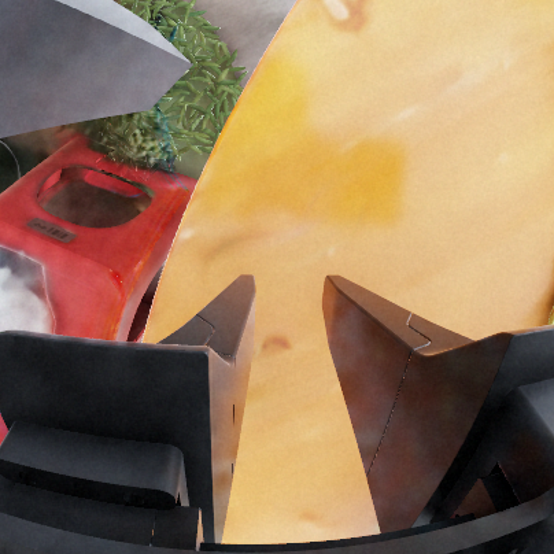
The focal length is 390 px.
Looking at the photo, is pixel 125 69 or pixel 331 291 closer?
pixel 331 291

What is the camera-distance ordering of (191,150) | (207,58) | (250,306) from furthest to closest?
(191,150) > (207,58) > (250,306)

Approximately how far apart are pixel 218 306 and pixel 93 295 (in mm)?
469

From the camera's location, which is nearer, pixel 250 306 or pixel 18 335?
pixel 18 335

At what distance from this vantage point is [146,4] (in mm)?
675

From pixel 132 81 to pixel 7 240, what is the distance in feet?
0.960

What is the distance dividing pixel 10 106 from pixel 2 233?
27.2 cm

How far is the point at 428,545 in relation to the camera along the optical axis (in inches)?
1.20

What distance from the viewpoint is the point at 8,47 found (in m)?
0.178

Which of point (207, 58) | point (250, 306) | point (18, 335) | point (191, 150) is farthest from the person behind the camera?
point (191, 150)

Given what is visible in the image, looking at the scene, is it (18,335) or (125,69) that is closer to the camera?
(18,335)

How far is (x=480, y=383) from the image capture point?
47mm

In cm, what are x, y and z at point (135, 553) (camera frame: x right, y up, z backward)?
(-1.2, -2.6, -2.8)

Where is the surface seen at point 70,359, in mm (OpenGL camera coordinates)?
(-22, -10, -38)

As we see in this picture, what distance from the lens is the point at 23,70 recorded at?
0.219 metres

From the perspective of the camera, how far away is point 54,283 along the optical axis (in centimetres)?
48.0

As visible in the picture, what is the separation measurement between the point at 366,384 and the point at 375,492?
0.025 meters

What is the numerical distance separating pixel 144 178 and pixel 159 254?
1.070ft

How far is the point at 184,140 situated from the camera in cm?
81.2

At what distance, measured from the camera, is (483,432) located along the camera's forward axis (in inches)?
1.95

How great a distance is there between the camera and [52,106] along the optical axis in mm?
321

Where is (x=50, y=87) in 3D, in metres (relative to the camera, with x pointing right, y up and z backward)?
(-0.204, 0.168, -0.281)

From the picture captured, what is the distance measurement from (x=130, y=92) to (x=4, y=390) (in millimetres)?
603
